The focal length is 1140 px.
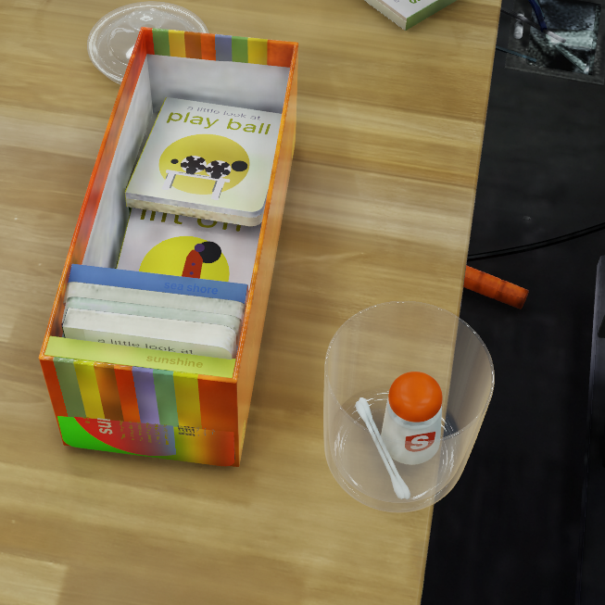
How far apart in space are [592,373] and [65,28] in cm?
89.7

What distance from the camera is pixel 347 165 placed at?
813 mm

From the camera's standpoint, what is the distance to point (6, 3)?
907mm

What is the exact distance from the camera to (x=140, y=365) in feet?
1.964

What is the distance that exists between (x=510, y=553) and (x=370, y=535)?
0.840 metres

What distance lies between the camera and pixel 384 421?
2.149 ft

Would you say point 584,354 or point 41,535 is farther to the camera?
point 584,354

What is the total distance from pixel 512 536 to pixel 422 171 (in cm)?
76.9

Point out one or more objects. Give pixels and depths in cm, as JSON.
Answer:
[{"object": "orange box", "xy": [224, 69], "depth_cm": 77.2}]

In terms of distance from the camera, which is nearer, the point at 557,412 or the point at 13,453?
the point at 13,453

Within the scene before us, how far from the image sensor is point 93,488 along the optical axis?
66.0cm

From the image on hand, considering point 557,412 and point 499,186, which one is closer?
point 557,412

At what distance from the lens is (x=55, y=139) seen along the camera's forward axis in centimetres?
82.1

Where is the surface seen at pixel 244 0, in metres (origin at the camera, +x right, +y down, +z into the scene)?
(-0.047, -0.243, 0.916)

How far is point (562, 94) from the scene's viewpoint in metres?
1.922

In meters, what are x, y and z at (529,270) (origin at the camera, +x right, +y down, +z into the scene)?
(0.337, -0.047, 1.700)

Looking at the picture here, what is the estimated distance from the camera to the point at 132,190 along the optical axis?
736mm

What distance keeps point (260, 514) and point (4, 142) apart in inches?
13.61
